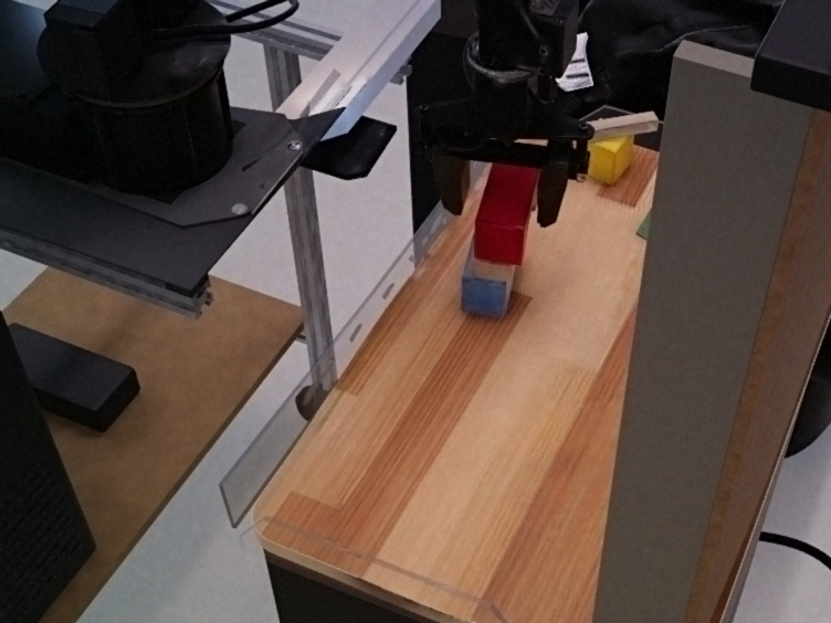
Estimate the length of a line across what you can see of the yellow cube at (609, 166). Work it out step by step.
True size: about 3.1 cm
Edge pixels: (608, 183), (611, 138)
Size in pixels = sqrt((611 - 608)^2 + (183 - 138)^2) = 45 px
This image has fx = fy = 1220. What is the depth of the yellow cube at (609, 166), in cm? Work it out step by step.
Distance from the camera = focal length * true size / size in pixels = 1220 * 3.1 / 45 = 84.0 cm
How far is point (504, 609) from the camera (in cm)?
61.4
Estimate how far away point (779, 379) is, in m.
0.485
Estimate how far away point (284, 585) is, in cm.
66.5
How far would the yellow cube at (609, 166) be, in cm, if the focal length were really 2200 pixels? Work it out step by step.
Distance from the camera = focal length * true size / size in pixels = 2200 * 3.1 / 45 = 151.6 cm
